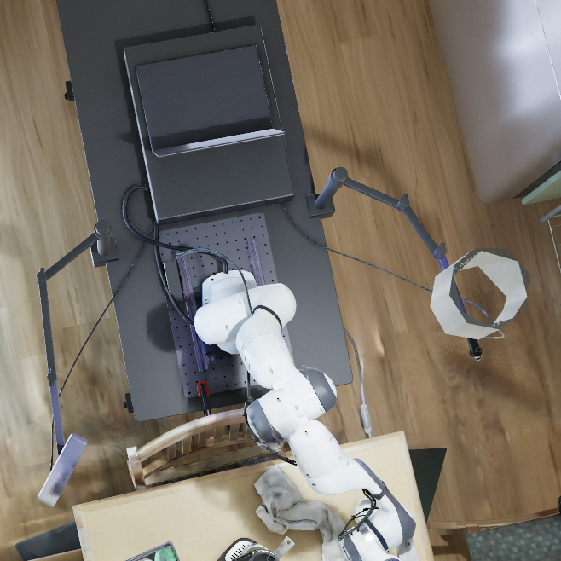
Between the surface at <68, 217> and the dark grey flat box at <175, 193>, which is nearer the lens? dark grey flat box at <175, 193>
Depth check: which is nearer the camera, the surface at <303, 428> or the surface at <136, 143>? surface at <303, 428>
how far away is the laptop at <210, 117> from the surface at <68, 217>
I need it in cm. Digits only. 98
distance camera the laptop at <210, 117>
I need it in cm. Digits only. 463
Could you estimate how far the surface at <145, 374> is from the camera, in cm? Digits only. 463
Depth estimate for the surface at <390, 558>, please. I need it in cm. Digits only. 408
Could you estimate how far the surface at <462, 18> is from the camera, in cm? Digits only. 515
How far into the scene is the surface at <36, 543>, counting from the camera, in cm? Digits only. 520
